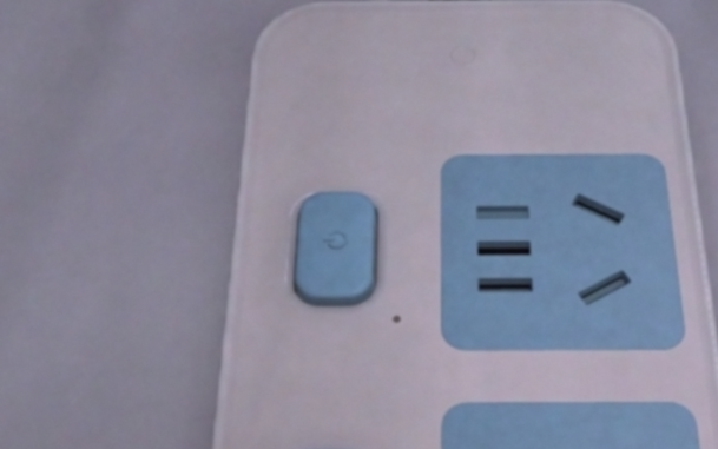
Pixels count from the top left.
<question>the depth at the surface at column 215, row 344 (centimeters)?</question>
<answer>Approximately 20.5 cm.</answer>
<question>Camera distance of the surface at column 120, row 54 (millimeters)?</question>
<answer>242 mm or so.</answer>
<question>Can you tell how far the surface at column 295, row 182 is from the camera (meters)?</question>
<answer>It's 0.186 m away.</answer>
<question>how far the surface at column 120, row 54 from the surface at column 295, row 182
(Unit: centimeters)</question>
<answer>About 7.2 cm apart.</answer>
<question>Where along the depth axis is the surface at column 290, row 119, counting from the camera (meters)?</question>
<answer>The depth is 0.193 m.</answer>
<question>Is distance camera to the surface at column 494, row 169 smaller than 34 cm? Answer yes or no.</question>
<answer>yes</answer>
